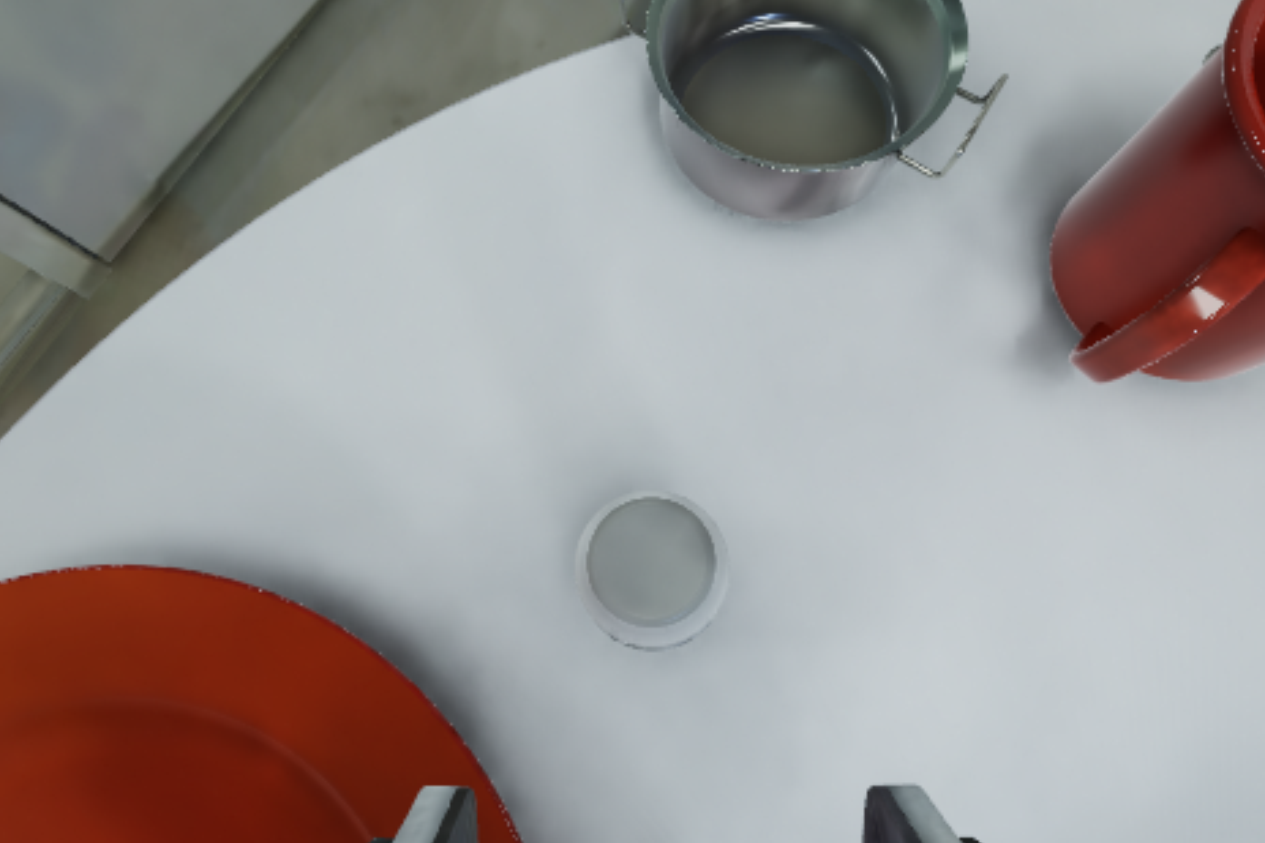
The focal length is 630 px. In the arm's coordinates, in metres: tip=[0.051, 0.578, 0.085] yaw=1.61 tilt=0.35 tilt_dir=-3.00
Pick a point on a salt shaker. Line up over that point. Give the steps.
Salt shaker: at (644, 598)
Spot straight below the gripper: (662, 707)
Error right in the picture ≈ -0.005 m
Error up in the picture ≈ 0.032 m
Picture right, in the arm's axes = (cos(yaw), sin(yaw)) = (cos(1.61), sin(1.61)) = (-0.039, 0.999)
Picture up, in the arm's axes = (-sin(yaw), cos(yaw)) = (-0.999, -0.039)
Move = error right × picture right + error up × picture up = -0.005 × (-0.039, 0.999) + 0.032 × (-0.999, -0.039) = (-0.032, -0.006) m
Target = tip + move = (0.051, 0.578) + (-0.032, -0.006) = (0.019, 0.572) m
Distance to move = √((-0.032)² + (-0.006)²) = 0.033 m
Lined up to begin with (within 0.02 m)? 0.033 ≥ 0.02, so no
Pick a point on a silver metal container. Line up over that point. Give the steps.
Silver metal container: at (830, 4)
Spot straight below the gripper: (662, 707)
Error right in the picture ≈ 0.064 m
Error up in the picture ≈ 0.249 m
Picture right, in the arm's axes = (cos(yaw), sin(yaw)) = (cos(1.61), sin(1.61)) = (-0.039, 0.999)
Picture up, in the arm's axes = (-sin(yaw), cos(yaw)) = (-0.999, -0.039)
Move = error right × picture right + error up × picture up = 0.064 × (-0.039, 0.999) + 0.249 × (-0.999, -0.039) = (-0.251, 0.054) m
Target = tip + move = (0.051, 0.578) + (-0.251, 0.054) = (-0.200, 0.632) m
Distance to move = √((-0.251)² + 0.054²) = 0.257 m
Lined up to begin with (within 0.02 m)? 0.257 ≥ 0.02, so no
